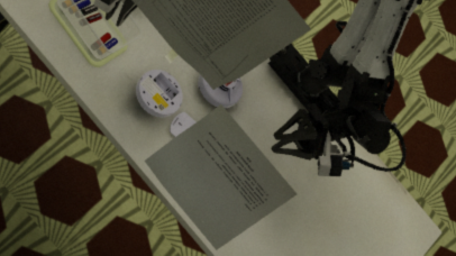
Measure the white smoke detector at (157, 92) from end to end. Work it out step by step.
Actual span ≈ 9.6 cm
Edge pixels: (141, 76), (176, 111)
Span in the image = √((176 − 141)² + (111 − 76)²) = 49 px
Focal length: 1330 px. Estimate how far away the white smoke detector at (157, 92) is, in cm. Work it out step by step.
Distance = focal length × actual span / span in the image = 1330 × 9.6 / 49 = 260.6 cm
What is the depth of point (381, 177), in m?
2.87
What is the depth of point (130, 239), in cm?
336.5
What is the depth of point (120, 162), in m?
3.44
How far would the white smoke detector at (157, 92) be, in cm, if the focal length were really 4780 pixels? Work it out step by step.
Distance = focal length × actual span / span in the image = 4780 × 9.6 / 49 = 936.5 cm
